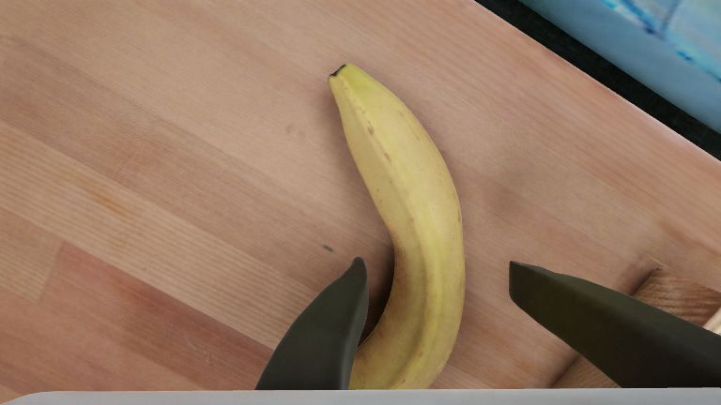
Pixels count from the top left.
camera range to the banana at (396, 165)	0.13 meters
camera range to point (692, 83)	0.39 meters
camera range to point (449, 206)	0.14 meters
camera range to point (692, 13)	0.32 meters
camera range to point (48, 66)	0.16 meters
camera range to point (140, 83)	0.16 meters
